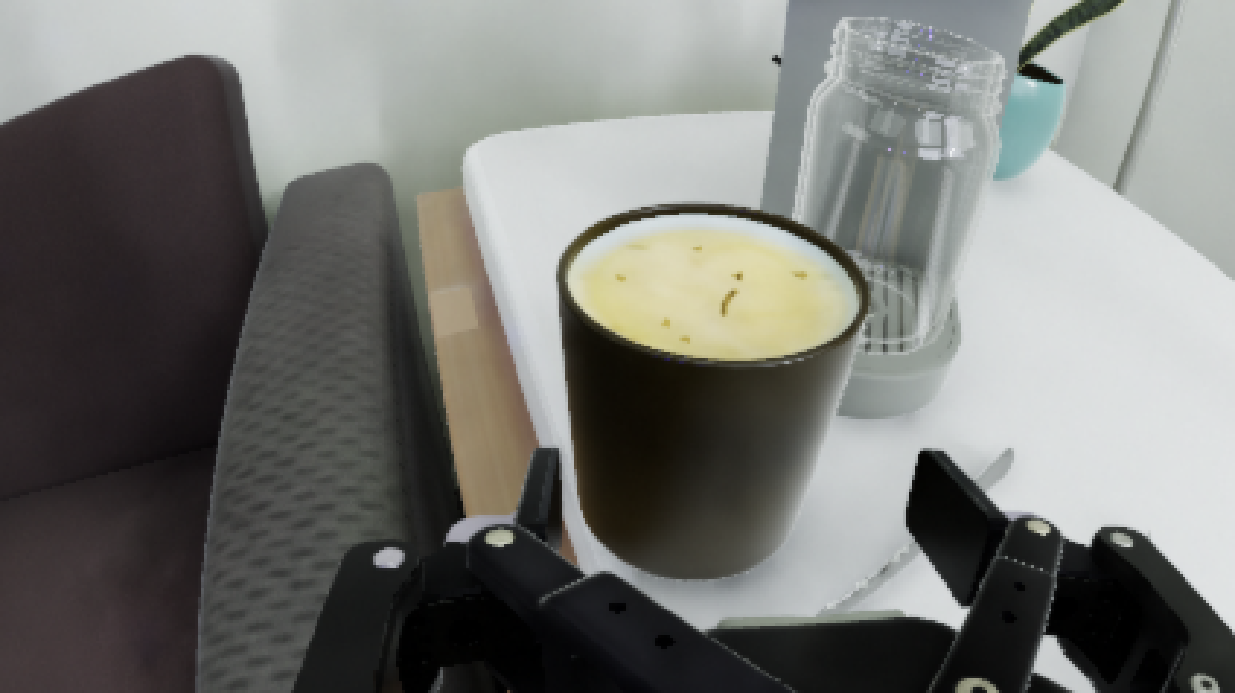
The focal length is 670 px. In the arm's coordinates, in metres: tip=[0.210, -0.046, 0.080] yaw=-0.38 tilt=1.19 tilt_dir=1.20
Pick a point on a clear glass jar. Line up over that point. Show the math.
Clear glass jar: pixel (889, 214)
Going straight down, the gripper lands at: (708, 606)
Error right in the image ≈ 0.067 m
Error up in the image ≈ 0.099 m
Image right, in the arm's axes = (cos(yaw), sin(yaw)) = (cos(-0.38), sin(-0.38)) = (0.929, -0.371)
Image up, in the arm's axes = (-sin(yaw), cos(yaw)) = (0.371, 0.929)
Move = error right × image right + error up × image up = 0.067 × (0.929, -0.371) + 0.099 × (0.371, 0.929) = (0.099, 0.067) m
Goal = tip + move = (0.210, -0.046) + (0.099, 0.067) = (0.309, 0.021) m
Length of the move = √(0.099² + 0.067²) = 0.120 m
Lined up before moving (within 0.02 m)? 0.120 ≥ 0.02, so no
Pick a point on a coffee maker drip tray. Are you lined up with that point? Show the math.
Coffee maker drip tray: pixel (921, 388)
Going straight down, the gripper lands at: (708, 606)
Error right in the image ≈ 0.101 m
Error up in the image ≈ 0.091 m
Image right, in the arm's axes = (cos(yaw), sin(yaw)) = (cos(-0.38), sin(-0.38)) = (0.929, -0.371)
Image up, in the arm's axes = (-sin(yaw), cos(yaw)) = (0.371, 0.929)
Move = error right × image right + error up × image up = 0.101 × (0.929, -0.371) + 0.091 × (0.371, 0.929) = (0.128, 0.047) m
Goal = tip + move = (0.210, -0.046) + (0.128, 0.047) = (0.338, 0.001) m
Length of the move = √(0.128² + 0.047²) = 0.136 m
Lined up (within 0.02 m)? 0.136 ≥ 0.02, so no
